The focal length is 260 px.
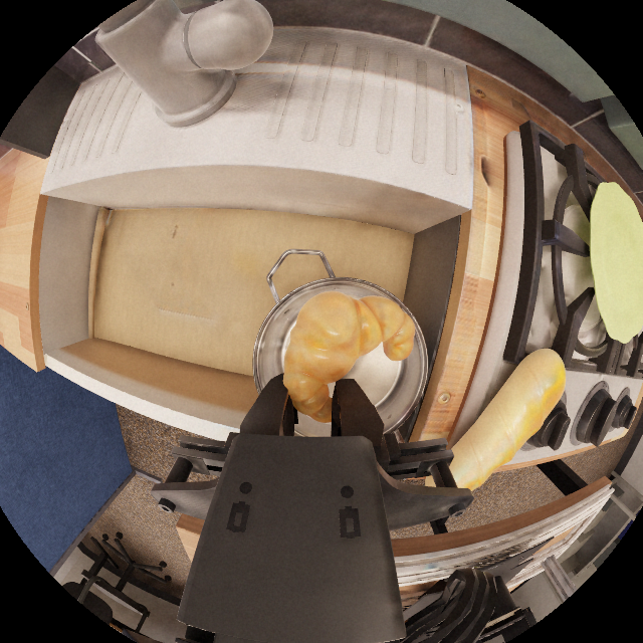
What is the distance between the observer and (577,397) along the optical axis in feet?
0.369

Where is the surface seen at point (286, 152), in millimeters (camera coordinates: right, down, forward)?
(-16, -80, 102)

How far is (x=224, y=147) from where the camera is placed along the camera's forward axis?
0.333 ft

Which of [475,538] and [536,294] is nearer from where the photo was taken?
[536,294]

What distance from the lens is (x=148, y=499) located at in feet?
2.689

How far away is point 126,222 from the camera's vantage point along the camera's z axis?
20.2 centimetres

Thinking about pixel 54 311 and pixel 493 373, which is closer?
pixel 493 373

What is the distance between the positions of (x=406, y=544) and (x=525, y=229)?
0.276 metres

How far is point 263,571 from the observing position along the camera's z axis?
0.021 m

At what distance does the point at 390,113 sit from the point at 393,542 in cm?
33.2

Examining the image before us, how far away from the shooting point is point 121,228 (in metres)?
0.203

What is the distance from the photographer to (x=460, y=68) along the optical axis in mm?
87

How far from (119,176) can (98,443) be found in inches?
37.03

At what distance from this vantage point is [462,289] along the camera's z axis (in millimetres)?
113

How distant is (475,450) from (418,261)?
0.136 meters

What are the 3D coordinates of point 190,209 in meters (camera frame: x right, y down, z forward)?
(-0.121, -0.104, 0.199)

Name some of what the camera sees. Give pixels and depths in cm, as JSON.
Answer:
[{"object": "bread", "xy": [533, 380], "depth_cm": 8.3}, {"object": "croissant", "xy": [320, 342], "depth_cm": 9.1}, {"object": "stove knob", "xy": [592, 422], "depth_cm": 10.4}]
